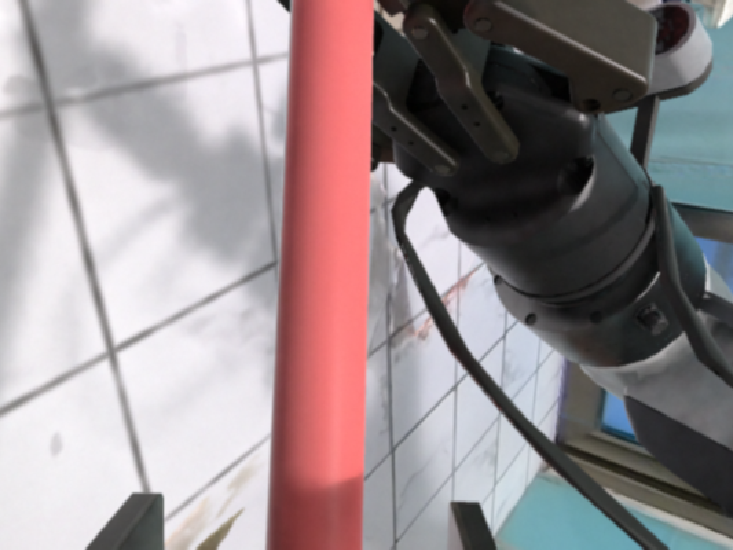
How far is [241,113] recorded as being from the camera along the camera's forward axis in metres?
0.438

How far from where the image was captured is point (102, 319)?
386 millimetres

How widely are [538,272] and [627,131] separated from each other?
57.4cm

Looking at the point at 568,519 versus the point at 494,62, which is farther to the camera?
the point at 568,519

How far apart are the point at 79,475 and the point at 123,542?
1.022ft

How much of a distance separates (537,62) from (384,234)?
406 mm

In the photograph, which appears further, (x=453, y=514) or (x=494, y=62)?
(x=494, y=62)

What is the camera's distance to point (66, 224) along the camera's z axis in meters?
0.353

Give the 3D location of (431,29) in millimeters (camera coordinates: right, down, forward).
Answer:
(19, -72, 191)

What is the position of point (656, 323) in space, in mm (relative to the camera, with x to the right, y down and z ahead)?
(120, 20, 271)

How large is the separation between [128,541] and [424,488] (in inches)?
30.14

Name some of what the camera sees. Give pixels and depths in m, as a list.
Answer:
- red broom (332, 393): 0.162 m

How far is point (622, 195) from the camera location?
248 mm

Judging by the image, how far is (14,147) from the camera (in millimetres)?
321

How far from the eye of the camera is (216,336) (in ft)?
1.536

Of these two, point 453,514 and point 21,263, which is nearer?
point 453,514

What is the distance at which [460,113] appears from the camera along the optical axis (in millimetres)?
216

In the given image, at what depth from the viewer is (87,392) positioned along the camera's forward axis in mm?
389
